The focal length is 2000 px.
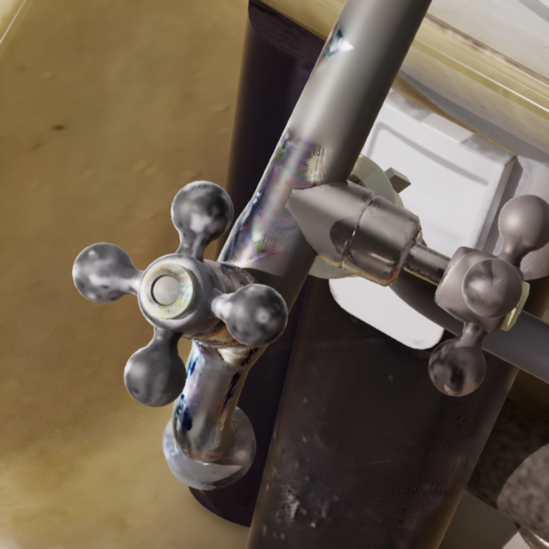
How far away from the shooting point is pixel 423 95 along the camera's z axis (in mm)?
907

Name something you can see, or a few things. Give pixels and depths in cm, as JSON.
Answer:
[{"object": "tap handle", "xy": [166, 287], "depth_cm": 50.5}, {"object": "silver faucet tap", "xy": [312, 174], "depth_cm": 54.4}, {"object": "valve handle", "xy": [500, 301], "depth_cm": 51.9}]

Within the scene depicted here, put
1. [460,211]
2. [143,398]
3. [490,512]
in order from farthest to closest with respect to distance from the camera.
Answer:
[490,512], [460,211], [143,398]

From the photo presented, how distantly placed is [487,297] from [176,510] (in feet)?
1.90

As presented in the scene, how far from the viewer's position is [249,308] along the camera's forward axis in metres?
0.50

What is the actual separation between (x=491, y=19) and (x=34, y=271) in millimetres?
369

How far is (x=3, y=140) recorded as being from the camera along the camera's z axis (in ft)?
2.98

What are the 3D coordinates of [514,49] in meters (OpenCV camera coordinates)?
(0.088, -0.082, 0.732)

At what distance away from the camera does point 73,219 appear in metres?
0.99

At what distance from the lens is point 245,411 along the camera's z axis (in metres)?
1.02

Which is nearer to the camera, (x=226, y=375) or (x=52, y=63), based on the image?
(x=226, y=375)

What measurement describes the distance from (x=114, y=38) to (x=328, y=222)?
41.5 centimetres

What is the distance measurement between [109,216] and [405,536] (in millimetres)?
219

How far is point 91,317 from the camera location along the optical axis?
104.7cm

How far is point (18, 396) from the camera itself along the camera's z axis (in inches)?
40.58

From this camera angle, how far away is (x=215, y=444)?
0.56m

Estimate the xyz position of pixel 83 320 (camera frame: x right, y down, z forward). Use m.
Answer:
(-0.099, 0.024, 1.043)

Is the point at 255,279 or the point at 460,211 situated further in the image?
the point at 460,211
